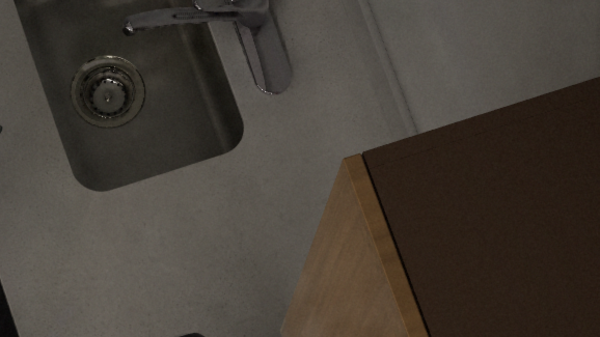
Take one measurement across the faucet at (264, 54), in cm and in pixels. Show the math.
Physical size ≈ 10.6 cm
Opposite edges: (255, 28), (278, 94)
Size in the image = sqrt((278 - 255)^2 + (94 - 28)^2) = 70 px
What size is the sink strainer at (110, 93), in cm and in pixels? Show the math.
Physical size ≈ 7.9 cm
Opposite edges: (83, 93), (133, 93)
Size in the image = 133 - 83 = 50 px
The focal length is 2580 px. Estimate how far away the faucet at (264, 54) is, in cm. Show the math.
Depth = focal length * physical size / size in the image = 2580 * 10.6 / 70 = 390.7 cm
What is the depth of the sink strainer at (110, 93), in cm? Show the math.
Depth = focal length * physical size / size in the image = 2580 * 7.9 / 50 = 407.6 cm
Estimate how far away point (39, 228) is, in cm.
377.2
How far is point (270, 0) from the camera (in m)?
3.883
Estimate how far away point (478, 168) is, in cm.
251.2
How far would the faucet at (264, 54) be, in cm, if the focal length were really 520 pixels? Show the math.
Depth = focal length * physical size / size in the image = 520 * 10.6 / 70 = 78.7 cm
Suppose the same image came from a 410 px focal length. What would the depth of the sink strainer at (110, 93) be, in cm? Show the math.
Depth = focal length * physical size / size in the image = 410 * 7.9 / 50 = 64.8 cm
